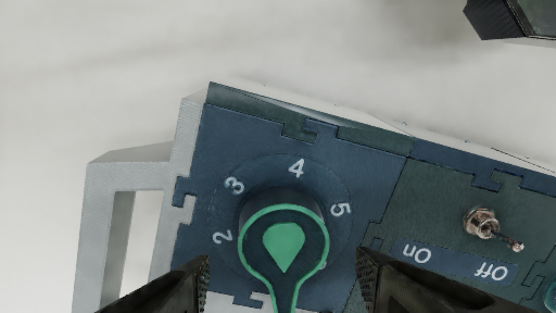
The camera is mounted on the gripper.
Input: How much further along its pointing direction must the tool tip go to reach the level of the point at <551, 270>?
Output: I'd say 0.029 m.
Input: How much further along its pointing direction must the tool tip go to reach the level of the point at <228, 9>?
Output: I'd say 0.108 m.
Input: How much further along its pointing direction must the tool tip go to reach the level of the point at <522, 287>?
Output: I'd say 0.029 m.
Input: How far do the fingertips need to slide left or right to match up with the point at <228, 9>?
Output: About 0.031 m to the left.
Input: Across and up/down, how far is the point at <551, 270> from where the TCP is pointing?
Output: Just 0.153 m to the right and 0.029 m down.
Input: In its own camera frame, must the tool tip rise or drop to point straight at the point at <522, 287>?
Output: Needs to go down.
